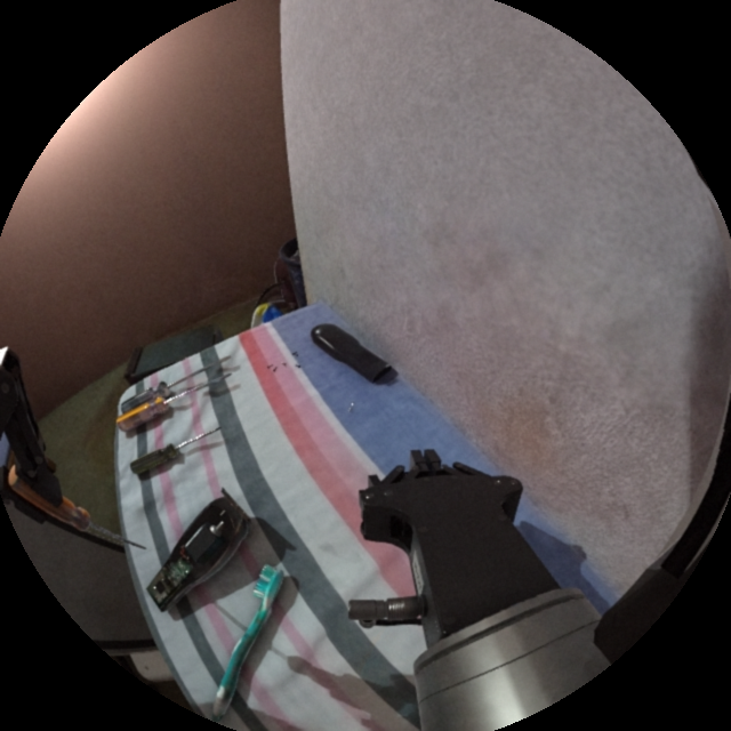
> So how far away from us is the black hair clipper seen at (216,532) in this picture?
I'd estimate 0.164 meters.
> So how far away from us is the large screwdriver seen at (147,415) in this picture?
I'd estimate 0.253 meters.
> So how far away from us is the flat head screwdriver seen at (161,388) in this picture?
I'd estimate 0.277 meters.
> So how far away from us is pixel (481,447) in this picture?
I'd estimate 0.241 meters.
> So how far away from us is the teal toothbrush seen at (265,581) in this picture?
I'd estimate 0.149 meters.
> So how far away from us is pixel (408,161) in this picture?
I'd estimate 0.161 meters.
